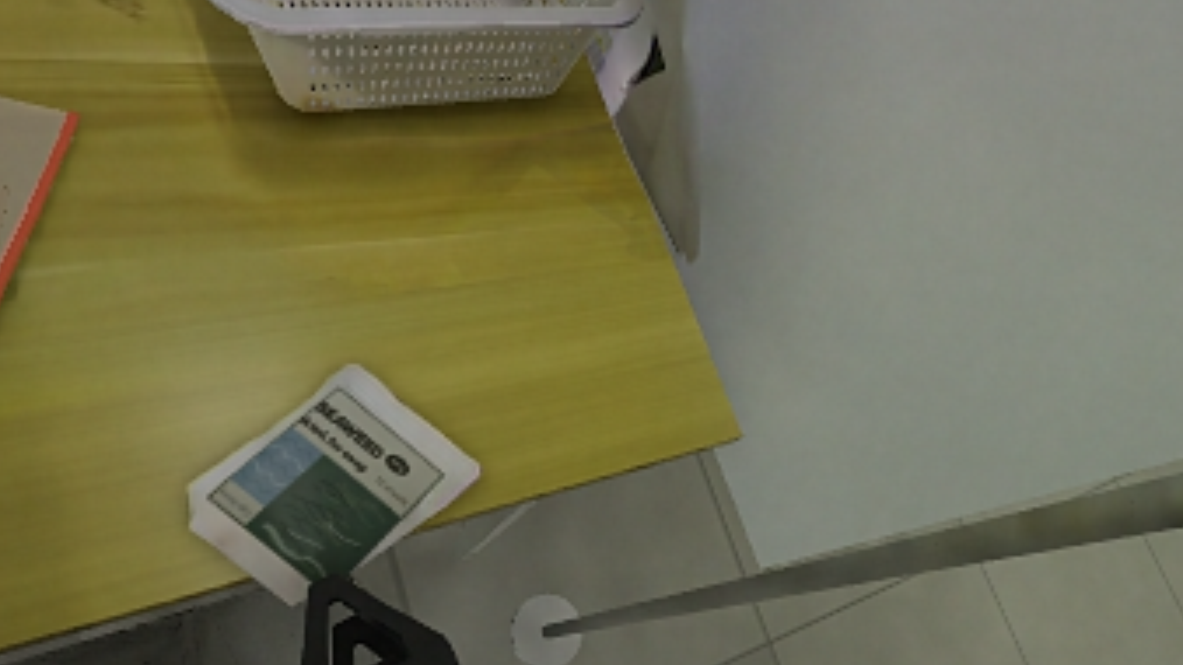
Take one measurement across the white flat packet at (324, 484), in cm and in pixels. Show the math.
True span ≈ 9.2 cm
Edge pixels: (276, 421), (377, 553)
Apparent span = √((377 − 276)² + (553 − 421)²) = 166 px
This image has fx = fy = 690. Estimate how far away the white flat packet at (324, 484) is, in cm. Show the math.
Depth = focal length × true span ÷ apparent span = 690 × 9.2 ÷ 166 = 38.2 cm
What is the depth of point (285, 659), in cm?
78.1
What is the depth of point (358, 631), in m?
0.375
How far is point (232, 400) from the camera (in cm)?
38.3
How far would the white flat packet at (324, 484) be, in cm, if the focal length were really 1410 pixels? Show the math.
Depth = focal length × true span ÷ apparent span = 1410 × 9.2 ÷ 166 = 78.1 cm
